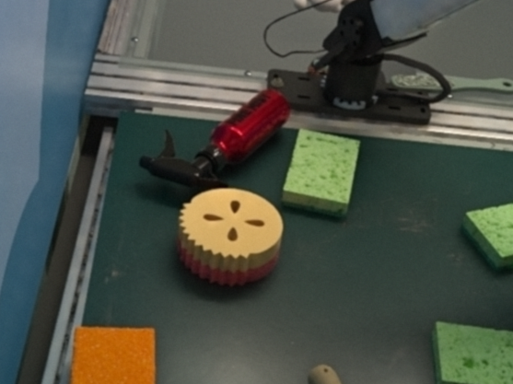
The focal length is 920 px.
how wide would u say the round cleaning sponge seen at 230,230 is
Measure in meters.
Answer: 0.10
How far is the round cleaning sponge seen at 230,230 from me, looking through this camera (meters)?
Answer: 0.88
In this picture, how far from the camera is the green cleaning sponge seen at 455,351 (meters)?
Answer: 0.82
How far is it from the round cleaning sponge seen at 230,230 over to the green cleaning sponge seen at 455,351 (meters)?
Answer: 0.24
